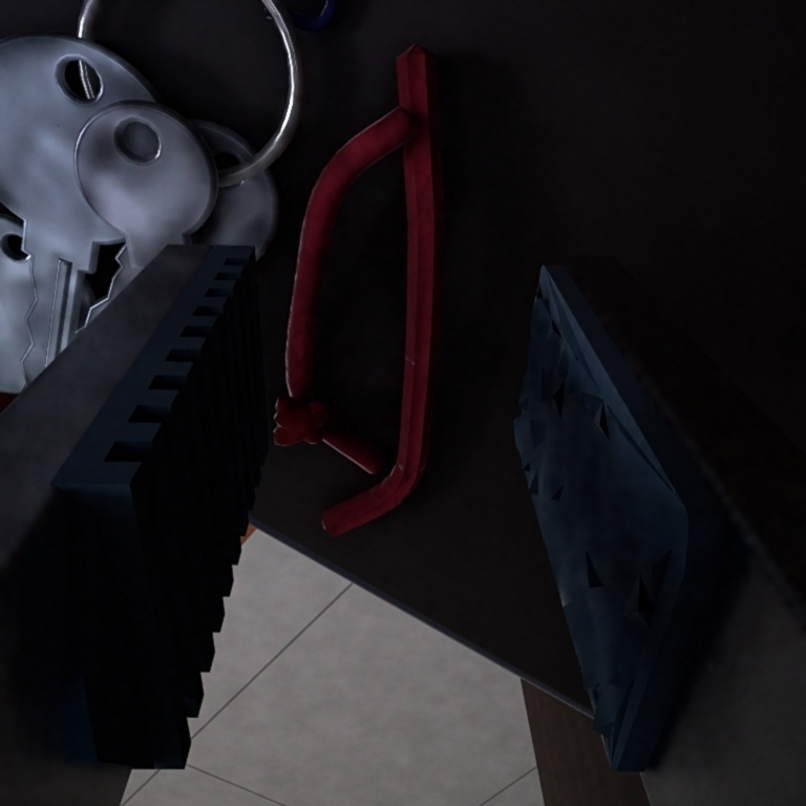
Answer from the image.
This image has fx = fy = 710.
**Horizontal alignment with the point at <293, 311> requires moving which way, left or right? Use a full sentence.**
In this image, the point at <293, 311> sits on the gripper's left.

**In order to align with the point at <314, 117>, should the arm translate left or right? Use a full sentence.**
In this image, the point at <314, 117> sits on the gripper's left.

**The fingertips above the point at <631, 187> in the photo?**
No.

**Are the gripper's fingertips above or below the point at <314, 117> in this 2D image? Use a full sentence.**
The gripper's fingertips appear below the point at <314, 117> in the 2D image.

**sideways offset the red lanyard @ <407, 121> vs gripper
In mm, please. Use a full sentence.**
The lateral move that lines the hand up with the red lanyard @ <407, 121> is 3 mm to the right.

